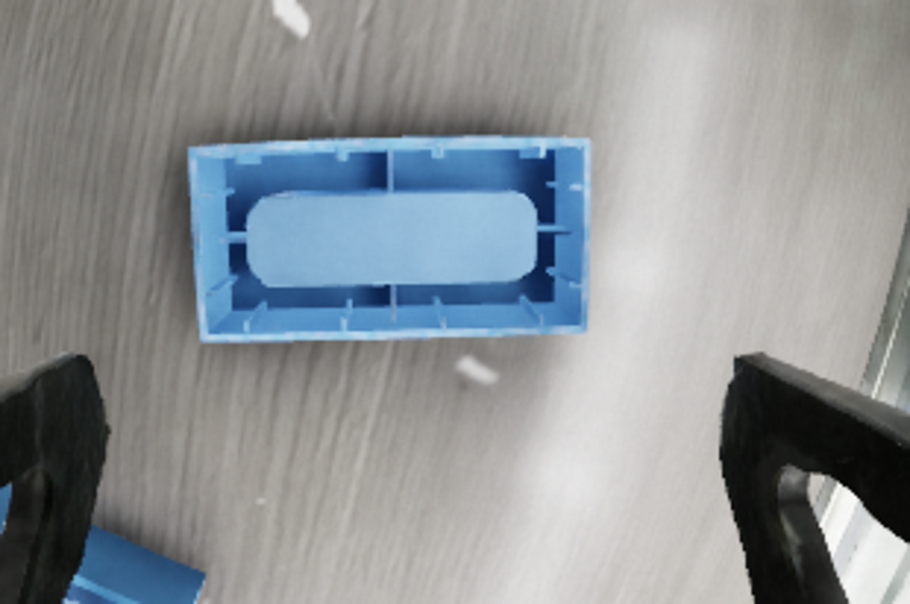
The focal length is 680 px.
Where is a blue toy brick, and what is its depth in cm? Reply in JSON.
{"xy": [488, 244], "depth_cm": 10.8}
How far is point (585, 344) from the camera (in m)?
0.135
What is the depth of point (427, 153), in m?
0.121
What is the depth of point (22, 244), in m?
0.130
